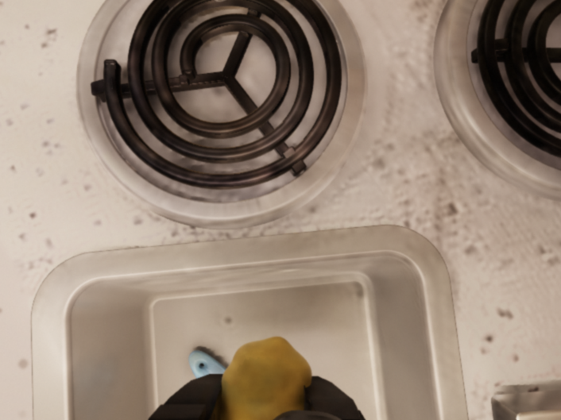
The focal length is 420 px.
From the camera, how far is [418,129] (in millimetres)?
198

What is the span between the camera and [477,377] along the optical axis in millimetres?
187

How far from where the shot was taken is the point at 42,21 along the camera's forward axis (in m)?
0.199

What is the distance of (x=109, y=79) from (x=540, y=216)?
20.4cm

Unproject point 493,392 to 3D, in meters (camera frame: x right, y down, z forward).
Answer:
(0.095, 0.081, 0.187)

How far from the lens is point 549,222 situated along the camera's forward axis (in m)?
0.195

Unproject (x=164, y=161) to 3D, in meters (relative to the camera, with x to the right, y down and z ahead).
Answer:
(-0.049, -0.020, 0.175)

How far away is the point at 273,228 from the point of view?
0.629ft

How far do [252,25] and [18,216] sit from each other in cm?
13.6

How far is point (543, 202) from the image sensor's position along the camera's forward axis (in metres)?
0.196

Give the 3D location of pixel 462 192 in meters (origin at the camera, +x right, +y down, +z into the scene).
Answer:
(0.085, -0.008, 0.195)

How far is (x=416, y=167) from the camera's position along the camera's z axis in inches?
7.71

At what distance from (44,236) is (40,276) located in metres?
0.018

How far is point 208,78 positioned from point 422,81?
10.1 centimetres

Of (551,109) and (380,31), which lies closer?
(551,109)

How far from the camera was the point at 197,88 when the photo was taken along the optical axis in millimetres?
189

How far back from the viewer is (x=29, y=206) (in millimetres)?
190

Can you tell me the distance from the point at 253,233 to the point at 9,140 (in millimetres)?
122

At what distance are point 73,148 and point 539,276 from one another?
0.223 meters
